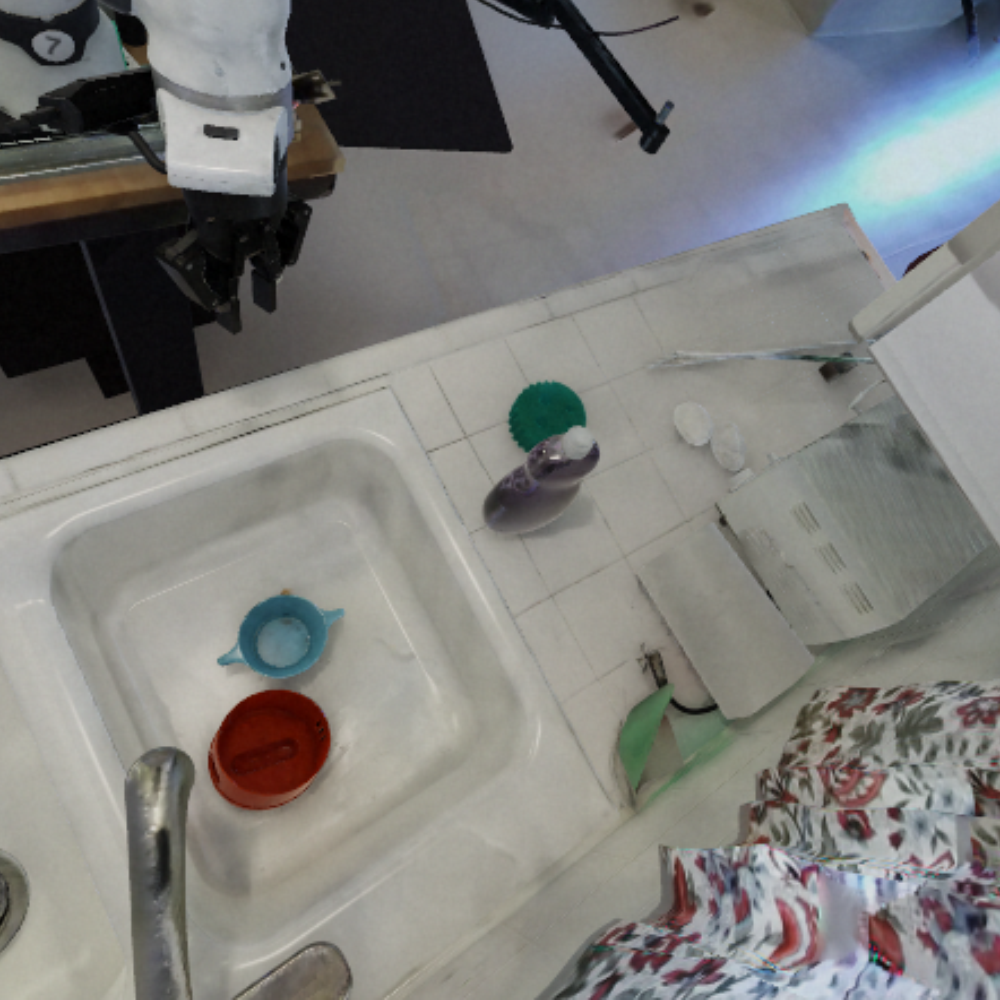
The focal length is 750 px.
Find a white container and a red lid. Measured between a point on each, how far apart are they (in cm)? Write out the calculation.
White container: pixel (718, 645), depth ≈ 84.4 cm
Red lid: pixel (254, 770), depth ≈ 88.2 cm
Offset in the image plane ≈ 56.4 cm
Depth offset = 88.2 − 84.4 = 3.8 cm
Straight-line distance = √(offset in the image plane² + depth offset²) = √(56.4² + 3.8²) = 56.5 cm
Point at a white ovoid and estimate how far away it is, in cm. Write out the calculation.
Position in the image: (729, 440)
Opposite edges: (676, 409), (744, 456)
Span in pixels = √((744 − 676)² + (456 − 409)²) = 83 px
True span ≈ 11.8 cm
Depth = focal length × true span ÷ span in pixels = 750 × 11.8 ÷ 83 = 106.6 cm
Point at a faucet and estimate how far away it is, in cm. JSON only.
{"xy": [157, 817], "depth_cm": 50.9}
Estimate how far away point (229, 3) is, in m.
0.450
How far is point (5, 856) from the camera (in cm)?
77.3
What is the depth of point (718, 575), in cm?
85.7
